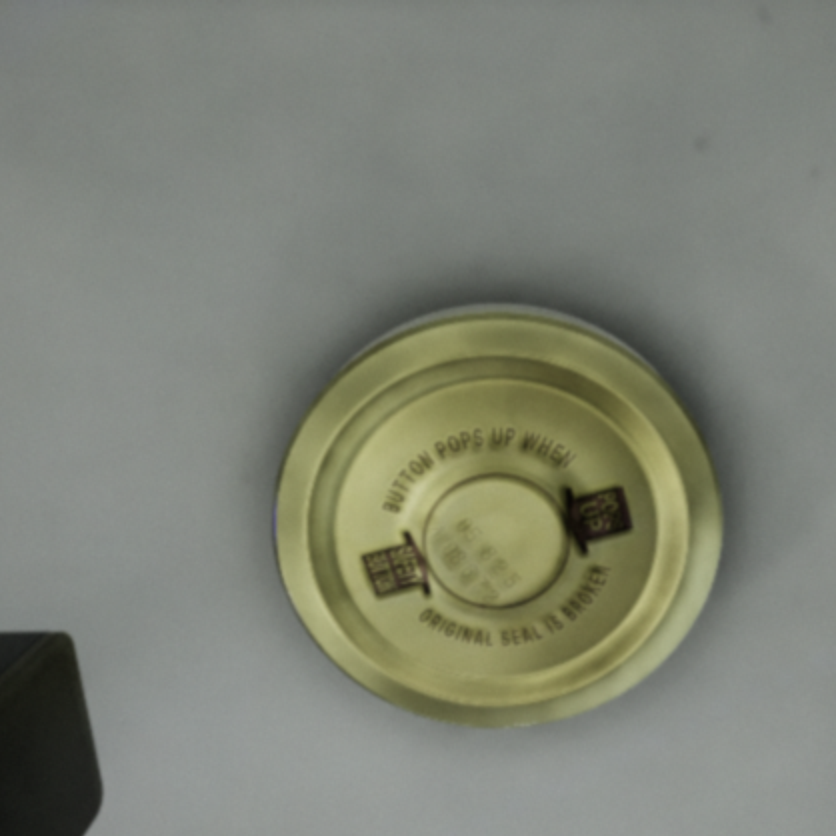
Input: Depth of the gold lid at [529, 497] from the viewer? [inches]
Output: 4.3
Input: How would the gripper need to translate, in its own coordinates, for its tips to touch the point at [171, 361]? [inches] Count right and down and forward as positive.
Output: [-1.8, -1.2, 1.4]
Input: Ignoring left-right and up-down, how far ahead of the fingers along the gripper's axis is the point at [163, 691]? [inches]
Output: 1.5
Input: The point at [163, 691] sits on which side of the fingers, left or right?
Output: left
Input: Using the camera on my hand, how far up or down is the gold lid at [529, 497] from where I point? [inches] Use signs: + is down.
Output: -0.5
Input: What side-to-side motion aligns the claw with the gold lid at [529, 497]? [inches] Count right as positive.
Output: 0.3
